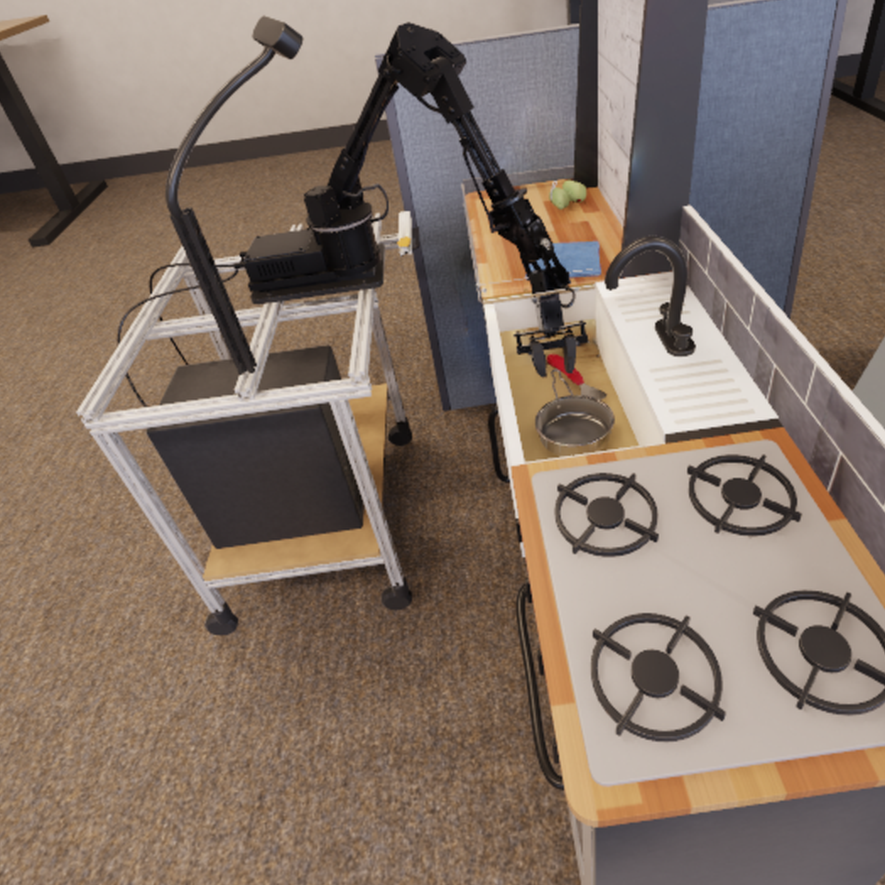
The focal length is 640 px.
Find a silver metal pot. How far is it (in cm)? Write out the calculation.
Location: (586, 426)
Edge pixels: (545, 404), (604, 447)
Size in pixels = sqrt((604 - 545)**2 + (447 - 404)**2) = 73 px
Real size ~ 9.6 cm
Depth = focal length * real size / size in pixels = 640 * 9.6 / 73 = 84.2 cm
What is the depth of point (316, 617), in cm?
113.7
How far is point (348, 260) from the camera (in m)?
0.95
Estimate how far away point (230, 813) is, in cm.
90.5
